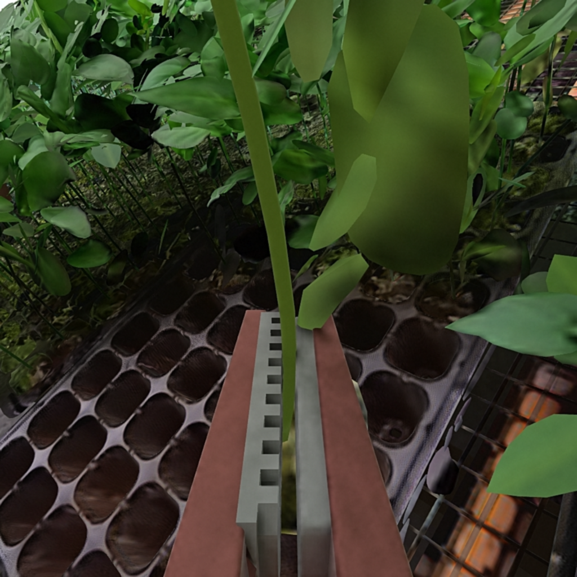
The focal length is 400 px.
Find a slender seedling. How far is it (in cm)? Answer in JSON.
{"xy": [418, 70], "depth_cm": 4.6}
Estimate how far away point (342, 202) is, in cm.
5.4
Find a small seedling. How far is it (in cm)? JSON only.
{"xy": [509, 320], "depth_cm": 11.8}
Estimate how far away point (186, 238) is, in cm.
41.5
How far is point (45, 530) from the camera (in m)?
0.25
